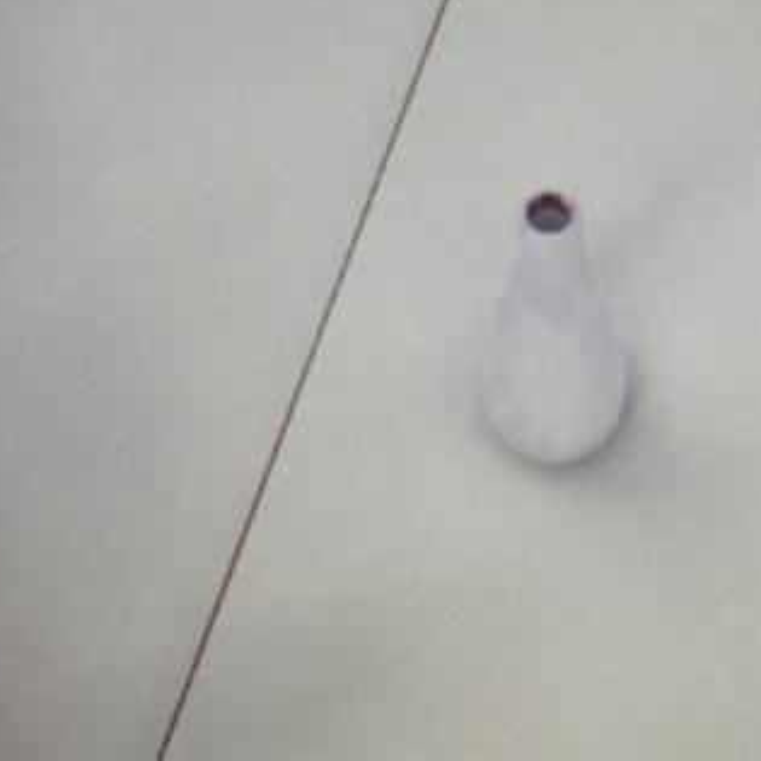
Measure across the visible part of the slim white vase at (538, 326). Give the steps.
Actual size ≈ 4.1 cm
Edges: (491, 326), (616, 326)
Apparent size = 616 − 491 = 125 px
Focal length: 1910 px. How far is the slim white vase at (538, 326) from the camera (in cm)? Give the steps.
Depth = focal length × actual size / apparent size = 1910 × 4.1 / 125 = 62.6 cm
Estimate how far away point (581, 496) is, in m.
0.665
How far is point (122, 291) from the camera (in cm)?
70.4
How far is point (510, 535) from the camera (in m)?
0.657
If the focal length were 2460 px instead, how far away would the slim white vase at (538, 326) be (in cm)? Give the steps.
Depth = focal length × actual size / apparent size = 2460 × 4.1 / 125 = 80.7 cm
